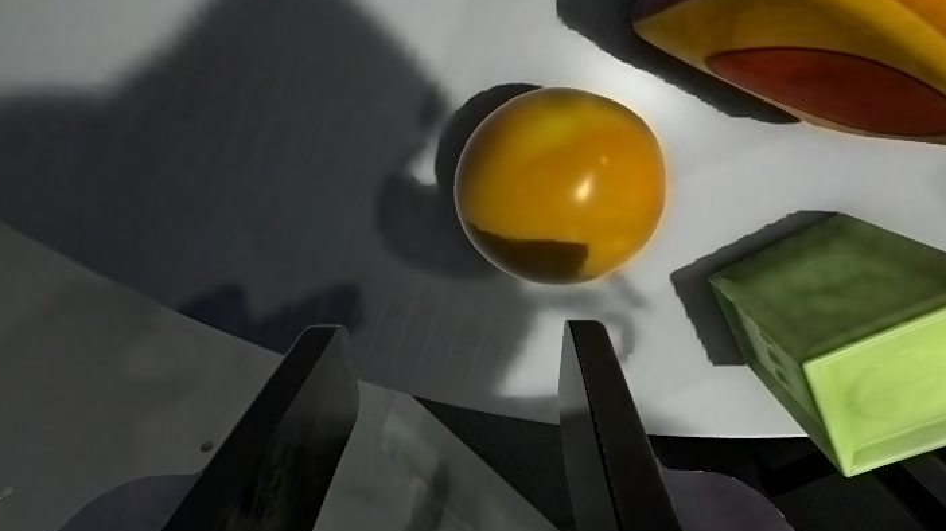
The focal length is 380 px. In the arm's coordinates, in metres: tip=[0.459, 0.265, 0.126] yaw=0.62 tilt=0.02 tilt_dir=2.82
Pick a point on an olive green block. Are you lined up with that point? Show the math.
Olive green block: at (843, 295)
Spot straight below the gripper: (479, 219)
Gap right in the image: about 0.117 m
Gap up in the image: about -0.012 m
Image right, in the arm's axes = (cos(yaw), sin(yaw)) = (cos(0.62), sin(0.62)) = (0.814, 0.581)
Image up, in the arm's axes = (-sin(yaw), cos(yaw)) = (-0.581, 0.814)
Move = gap right * image right + gap up * image up = 0.117 * (0.814, 0.581) + (-0.012) * (-0.581, 0.814) = (0.102, 0.058) m
Goal = tip + move = (0.459, 0.265) + (0.102, 0.058) = (0.561, 0.323) m
Distance to move = sqrt(0.102^2 + 0.058^2) = 0.117 m
Lined up (within 0.02 m)? 0.117 >= 0.02, so no
